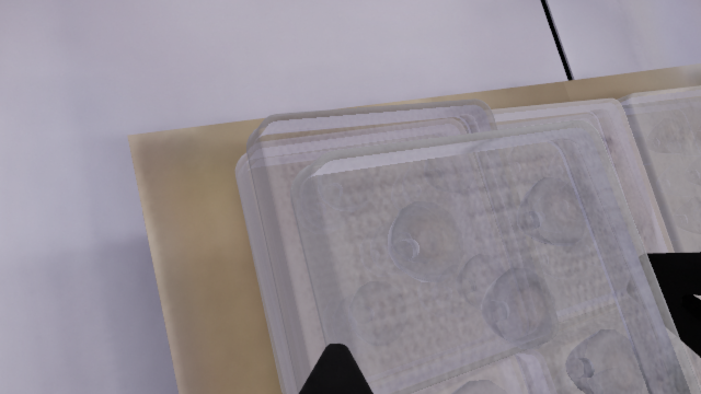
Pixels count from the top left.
Q: What is the distance between the camera and the point at (x=230, y=258)? Roughly is fine. Use a full sentence.
A: Seen from the camera, the point at (x=230, y=258) lies at a depth of 20 cm.
Q: Can you tell how far the point at (x=604, y=92) is from the camera? Roughly is fine. Use a full sentence.
A: Looking through the camera, the point at (x=604, y=92) is about 30 cm away.
Q: How far is the point at (x=209, y=178) to the point at (x=227, y=339)? Roughly is fine. Use a full sentence.
A: The direct distance between the point at (x=209, y=178) and the point at (x=227, y=339) works out to 7 cm.
Q: The point at (x=147, y=152) is how far from the camera? Roughly is fine. Use a full sentence.
A: The z-distance from the camera to the point at (x=147, y=152) is 19 cm.
Q: What depth would a depth sensor at the camera report for the point at (x=209, y=178)? Roughly is fine. Use a full sentence.
A: In camera coordinates, the point at (x=209, y=178) has a depth of 20 cm.
Q: How much is the distance from the point at (x=193, y=308) to the point at (x=215, y=374)? Roughly is fine. Use a full sentence.
A: The Euclidean distance from the point at (x=193, y=308) to the point at (x=215, y=374) measures 3 cm.
Q: how far away is the point at (x=215, y=374) from the camera in this shot
Roughly is fine. Use a full sentence.
A: From the lens, the point at (x=215, y=374) is about 18 cm away.
